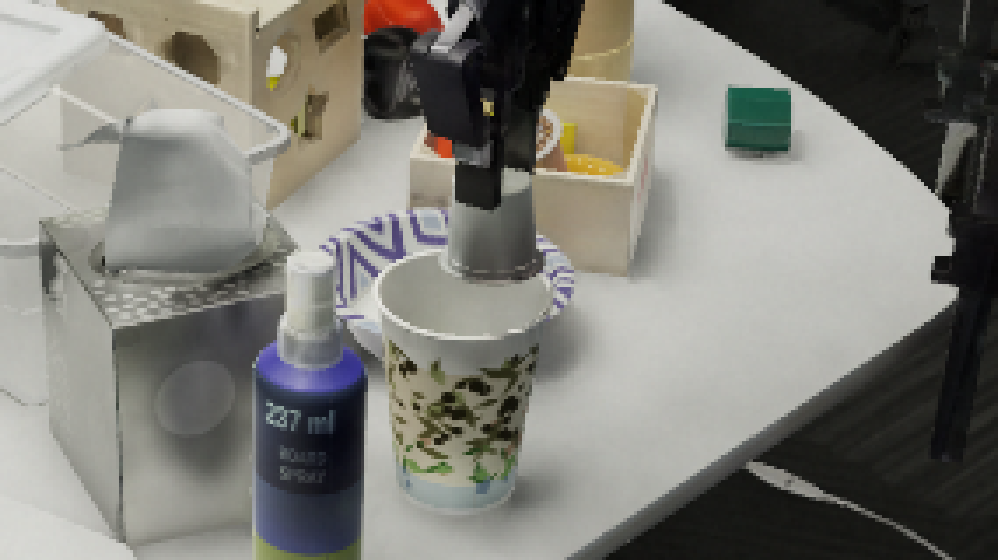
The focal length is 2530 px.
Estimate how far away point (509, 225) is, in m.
1.197
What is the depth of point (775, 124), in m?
1.602
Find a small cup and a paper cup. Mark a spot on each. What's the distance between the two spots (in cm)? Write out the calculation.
Small cup: at (481, 253), depth ≈ 120.2 cm
Paper cup: at (453, 358), depth ≈ 121.2 cm
Difference across the image ≈ 5.2 cm
Depth difference = 121.2 - 120.2 = 1.0 cm
Total distance = sqrt(difference across the image^2 + depth difference^2) = sqrt(5.2^2 + 1.0^2) = 5.3 cm
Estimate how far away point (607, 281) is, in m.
1.478
